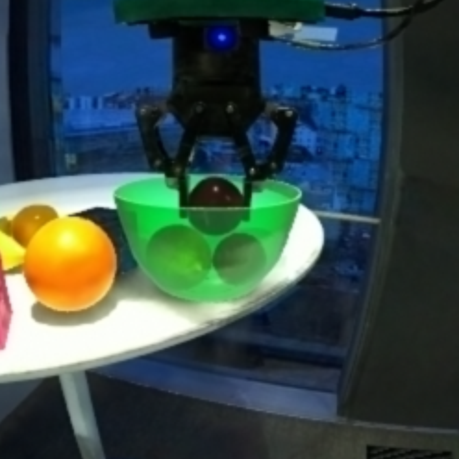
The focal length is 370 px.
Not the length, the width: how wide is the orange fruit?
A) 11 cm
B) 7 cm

B

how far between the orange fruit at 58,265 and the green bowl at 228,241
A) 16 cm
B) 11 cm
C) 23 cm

B

